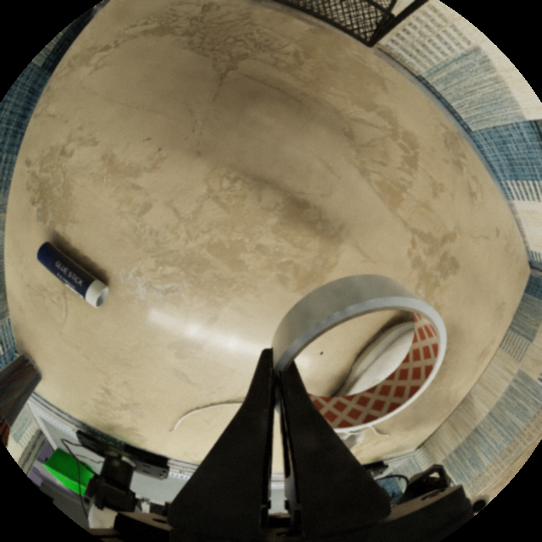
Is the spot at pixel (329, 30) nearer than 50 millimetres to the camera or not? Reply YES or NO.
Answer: NO
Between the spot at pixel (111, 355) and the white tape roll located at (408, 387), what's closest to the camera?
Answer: It's the white tape roll located at (408, 387).
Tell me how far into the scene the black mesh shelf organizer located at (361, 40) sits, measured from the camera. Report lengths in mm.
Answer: I'd say 82 millimetres.
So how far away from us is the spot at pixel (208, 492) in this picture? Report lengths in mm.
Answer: Looks like 30 millimetres.
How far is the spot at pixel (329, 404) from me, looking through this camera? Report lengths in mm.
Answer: It's 111 millimetres away.
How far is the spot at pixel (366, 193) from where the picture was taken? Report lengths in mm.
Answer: The spot at pixel (366, 193) sits about 194 millimetres away.
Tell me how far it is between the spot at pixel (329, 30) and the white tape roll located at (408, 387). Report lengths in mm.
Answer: approx 339 millimetres
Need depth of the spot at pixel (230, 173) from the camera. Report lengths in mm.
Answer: 173 millimetres.
